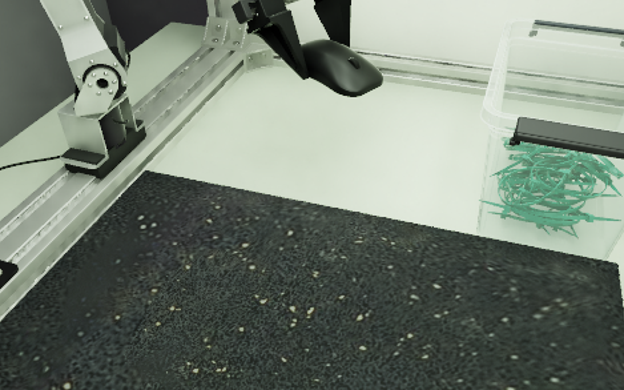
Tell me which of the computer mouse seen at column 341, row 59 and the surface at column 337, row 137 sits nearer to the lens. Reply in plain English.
Of the computer mouse seen at column 341, row 59 and the surface at column 337, row 137, the camera is closer to the computer mouse seen at column 341, row 59.
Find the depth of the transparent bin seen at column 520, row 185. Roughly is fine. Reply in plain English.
In camera coordinates, the transparent bin seen at column 520, row 185 has a depth of 59 cm.
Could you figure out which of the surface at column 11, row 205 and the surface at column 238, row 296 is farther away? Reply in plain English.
Comparing how far the surface at column 11, row 205 and the surface at column 238, row 296 are from the camera, the farther is the surface at column 11, row 205.
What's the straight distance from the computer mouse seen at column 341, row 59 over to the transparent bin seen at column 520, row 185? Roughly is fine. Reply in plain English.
The direct distance between the computer mouse seen at column 341, row 59 and the transparent bin seen at column 520, row 185 works out to 24 cm.
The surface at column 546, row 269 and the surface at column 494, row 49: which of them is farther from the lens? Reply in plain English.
As for the surface at column 546, row 269 and the surface at column 494, row 49, the farther away is the surface at column 494, row 49.
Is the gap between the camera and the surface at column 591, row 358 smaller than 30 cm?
No
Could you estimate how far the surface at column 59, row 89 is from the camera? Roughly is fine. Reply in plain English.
Seen from the camera, the surface at column 59, row 89 lies at a depth of 220 cm.
